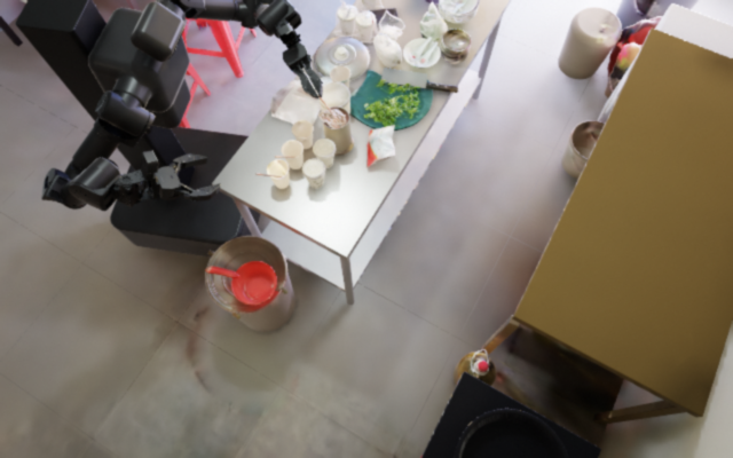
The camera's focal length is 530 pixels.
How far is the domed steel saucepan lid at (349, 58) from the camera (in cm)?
222.6
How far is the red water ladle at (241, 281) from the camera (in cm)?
207.7
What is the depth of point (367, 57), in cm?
215.7
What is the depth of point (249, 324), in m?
2.364
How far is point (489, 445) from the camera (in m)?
1.740
